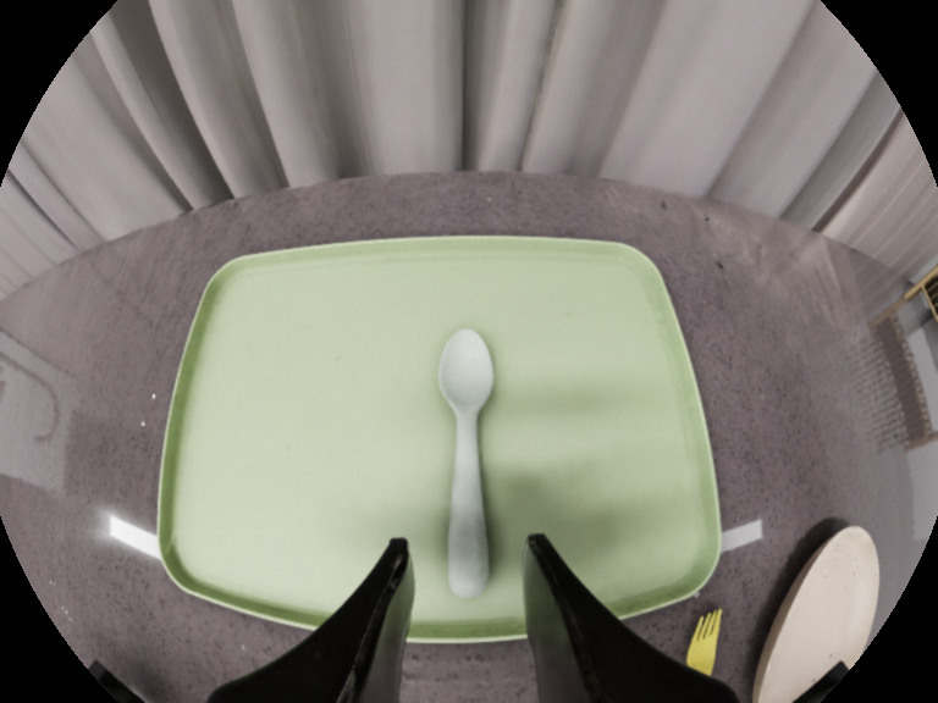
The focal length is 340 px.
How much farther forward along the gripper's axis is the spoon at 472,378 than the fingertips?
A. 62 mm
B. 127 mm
B. 127 mm
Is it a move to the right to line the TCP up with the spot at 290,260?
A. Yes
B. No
B. No
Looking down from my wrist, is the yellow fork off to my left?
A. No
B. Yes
A. No
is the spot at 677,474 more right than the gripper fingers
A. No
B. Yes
B. Yes
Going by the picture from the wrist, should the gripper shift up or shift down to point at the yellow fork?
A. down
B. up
A. down
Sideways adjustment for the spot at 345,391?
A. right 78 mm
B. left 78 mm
B. left 78 mm
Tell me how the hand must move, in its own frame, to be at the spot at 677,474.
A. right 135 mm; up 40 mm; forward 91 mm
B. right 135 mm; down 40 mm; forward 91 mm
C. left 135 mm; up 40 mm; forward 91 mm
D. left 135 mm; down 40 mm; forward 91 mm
B. right 135 mm; down 40 mm; forward 91 mm
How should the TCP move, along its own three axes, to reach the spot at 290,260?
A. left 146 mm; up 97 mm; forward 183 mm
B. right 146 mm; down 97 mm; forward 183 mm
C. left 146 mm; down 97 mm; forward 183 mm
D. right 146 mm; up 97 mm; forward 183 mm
A. left 146 mm; up 97 mm; forward 183 mm
